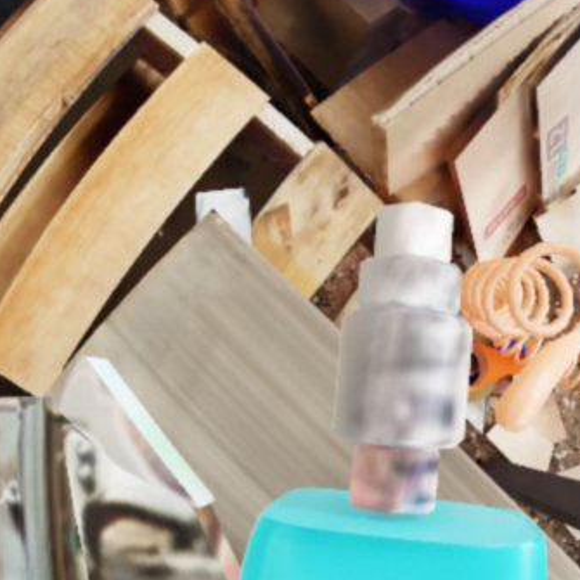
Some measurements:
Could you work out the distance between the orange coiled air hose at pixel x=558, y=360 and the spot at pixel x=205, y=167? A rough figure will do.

About 42cm.

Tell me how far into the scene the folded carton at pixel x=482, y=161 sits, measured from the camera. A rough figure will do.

About 62cm.

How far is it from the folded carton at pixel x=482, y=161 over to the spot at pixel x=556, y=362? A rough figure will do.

About 48cm.

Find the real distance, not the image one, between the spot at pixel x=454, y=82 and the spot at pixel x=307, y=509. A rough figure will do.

About 50cm.

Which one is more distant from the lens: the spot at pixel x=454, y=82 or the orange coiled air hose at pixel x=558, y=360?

The spot at pixel x=454, y=82.

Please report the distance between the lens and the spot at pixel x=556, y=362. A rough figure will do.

About 19cm.

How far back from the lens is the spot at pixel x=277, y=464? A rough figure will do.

About 21cm.

